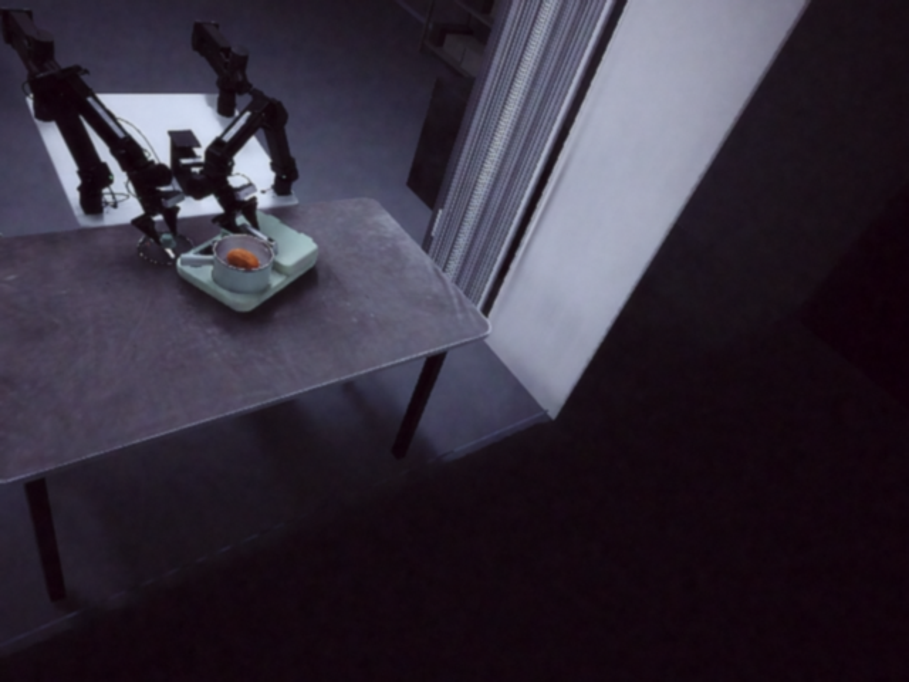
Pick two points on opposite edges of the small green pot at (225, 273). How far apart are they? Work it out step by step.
Real span ≈ 23.7 cm
Opposite edges: (180, 264), (272, 264)
Apparent span = 272 − 180 = 92 px
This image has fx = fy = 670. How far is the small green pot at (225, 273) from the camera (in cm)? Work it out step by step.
Distance = focal length × real span / apparent span = 670 × 23.7 / 92 = 172.6 cm
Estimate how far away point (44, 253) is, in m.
1.81
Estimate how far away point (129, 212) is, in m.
2.03
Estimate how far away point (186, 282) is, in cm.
189.1
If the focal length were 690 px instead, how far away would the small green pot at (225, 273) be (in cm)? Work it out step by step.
Distance = focal length × real span / apparent span = 690 × 23.7 / 92 = 177.8 cm
